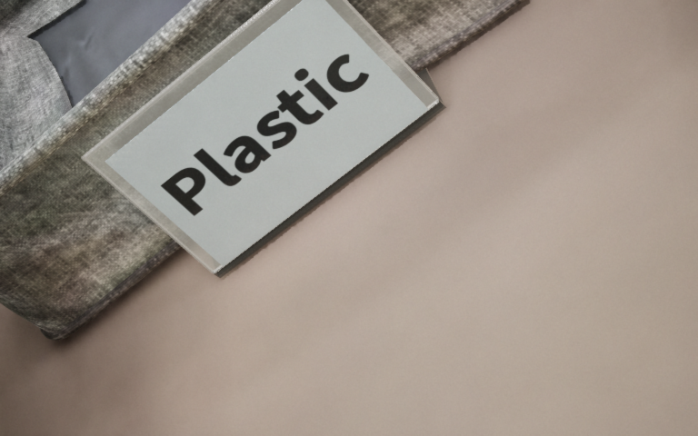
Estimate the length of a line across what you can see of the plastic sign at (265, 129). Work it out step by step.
Physical span: about 12.4 cm
Opposite edges: (153, 221), (380, 36)
Span in the image = sqrt((380 - 153)^2 + (221 - 36)^2) = 293 px
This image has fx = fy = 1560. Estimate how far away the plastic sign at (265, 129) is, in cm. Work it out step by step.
Distance = focal length * physical span / span in the image = 1560 * 12.4 / 293 = 66.0 cm
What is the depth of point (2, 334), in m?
0.743
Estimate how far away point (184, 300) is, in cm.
68.0
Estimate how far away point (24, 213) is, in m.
0.647
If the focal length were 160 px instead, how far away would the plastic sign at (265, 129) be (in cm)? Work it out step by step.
Distance = focal length * physical span / span in the image = 160 * 12.4 / 293 = 6.8 cm
